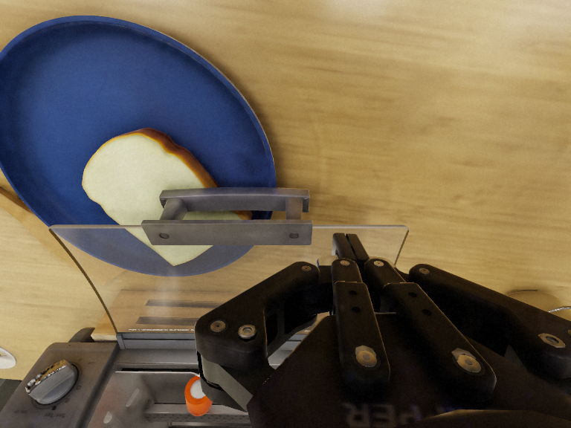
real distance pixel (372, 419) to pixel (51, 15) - 11.8 in
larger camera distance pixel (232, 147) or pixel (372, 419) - pixel (232, 147)
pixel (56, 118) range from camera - 9.2 in
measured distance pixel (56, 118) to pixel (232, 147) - 6.0 in
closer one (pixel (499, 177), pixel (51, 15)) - pixel (51, 15)
